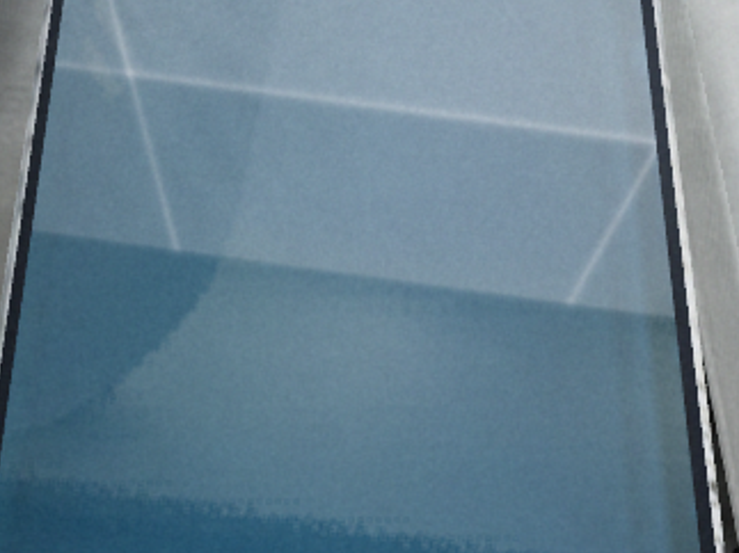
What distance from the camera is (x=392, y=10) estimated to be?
132 millimetres

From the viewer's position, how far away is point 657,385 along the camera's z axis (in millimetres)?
115

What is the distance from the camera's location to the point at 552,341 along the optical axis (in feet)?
0.38

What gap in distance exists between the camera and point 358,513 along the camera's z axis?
0.356 ft

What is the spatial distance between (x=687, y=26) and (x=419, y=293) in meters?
0.08

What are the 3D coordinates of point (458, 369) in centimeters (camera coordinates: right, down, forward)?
(0.9, 1.0, 11.5)

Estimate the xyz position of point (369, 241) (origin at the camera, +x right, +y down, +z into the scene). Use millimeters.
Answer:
(0, -4, 120)

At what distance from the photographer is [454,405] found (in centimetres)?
11.3

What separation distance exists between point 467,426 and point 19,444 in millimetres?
45

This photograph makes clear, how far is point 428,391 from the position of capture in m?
0.11

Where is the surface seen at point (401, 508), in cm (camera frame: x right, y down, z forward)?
(0.3, 2.3, 10.9)

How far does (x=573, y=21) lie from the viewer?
0.433 feet

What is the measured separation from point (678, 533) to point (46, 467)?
0.206ft

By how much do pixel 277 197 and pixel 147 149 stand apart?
0.02 meters

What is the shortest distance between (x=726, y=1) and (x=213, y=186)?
9.2 cm

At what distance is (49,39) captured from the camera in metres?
0.13

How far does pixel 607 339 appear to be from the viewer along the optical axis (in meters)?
0.12

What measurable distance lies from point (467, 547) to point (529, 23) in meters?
0.06
